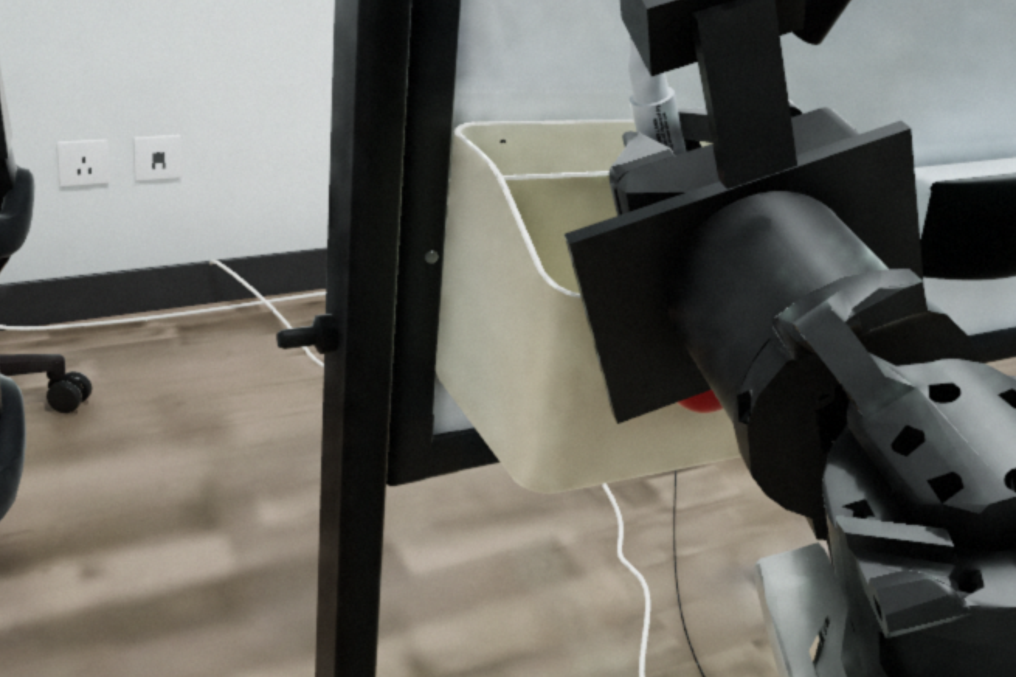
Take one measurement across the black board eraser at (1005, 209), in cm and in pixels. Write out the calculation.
Actual size ≈ 6.3 cm
Edge pixels: (1000, 158), (1012, 276)
Apparent size = √((1012 - 1000)² + (276 - 158)²) = 119 px
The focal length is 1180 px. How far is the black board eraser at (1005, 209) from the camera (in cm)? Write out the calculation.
Depth = focal length × actual size / apparent size = 1180 × 6.3 / 119 = 62.5 cm
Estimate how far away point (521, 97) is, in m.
0.472
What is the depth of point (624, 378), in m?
0.343
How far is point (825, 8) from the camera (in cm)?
44.8
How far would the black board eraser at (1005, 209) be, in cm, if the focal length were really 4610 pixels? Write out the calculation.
Depth = focal length × actual size / apparent size = 4610 × 6.3 / 119 = 244.1 cm
